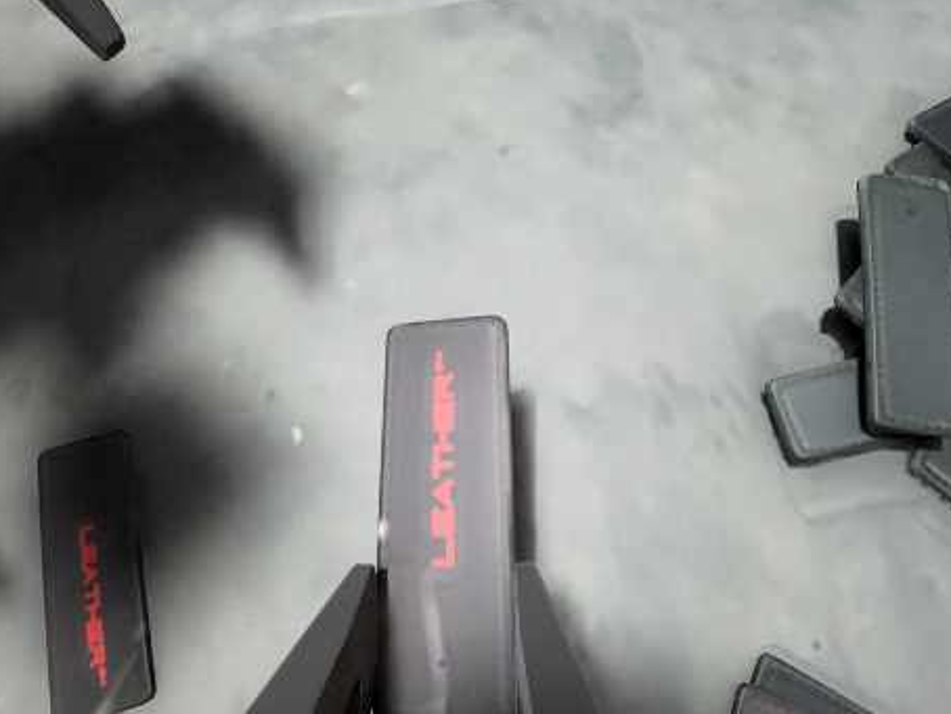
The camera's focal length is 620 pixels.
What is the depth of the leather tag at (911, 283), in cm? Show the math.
True span ≈ 6.4 cm
Edge pixels: (907, 176), (919, 435)
Span in the image = √((919 - 907)² + (435 - 176)²) = 259 px
Depth = focal length · true span / span in the image = 620 · 6.4 / 259 = 15.3 cm
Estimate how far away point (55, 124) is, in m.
0.19
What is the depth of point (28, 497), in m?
0.16
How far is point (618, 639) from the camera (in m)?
0.14
